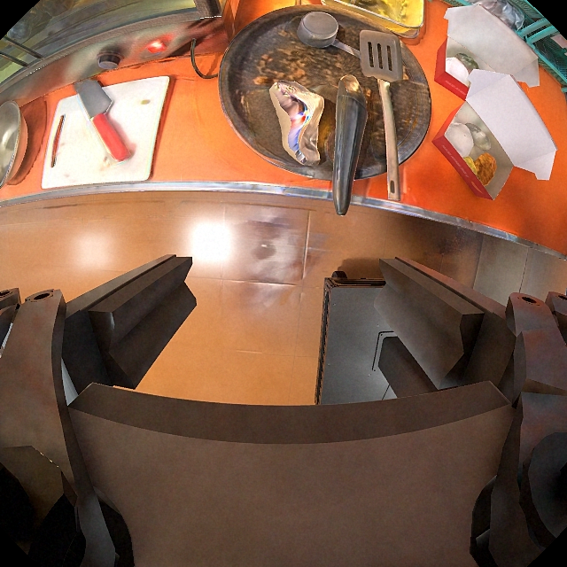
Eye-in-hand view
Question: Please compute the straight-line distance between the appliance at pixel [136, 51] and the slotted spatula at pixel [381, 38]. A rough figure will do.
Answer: About 43 centimetres

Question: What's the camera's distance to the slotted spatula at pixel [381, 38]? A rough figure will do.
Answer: About 27 centimetres

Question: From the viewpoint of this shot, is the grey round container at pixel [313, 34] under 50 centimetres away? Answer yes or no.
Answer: Yes

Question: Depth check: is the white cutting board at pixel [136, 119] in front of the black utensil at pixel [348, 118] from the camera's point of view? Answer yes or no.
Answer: No

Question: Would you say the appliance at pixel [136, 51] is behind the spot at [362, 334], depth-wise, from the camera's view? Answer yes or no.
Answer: No

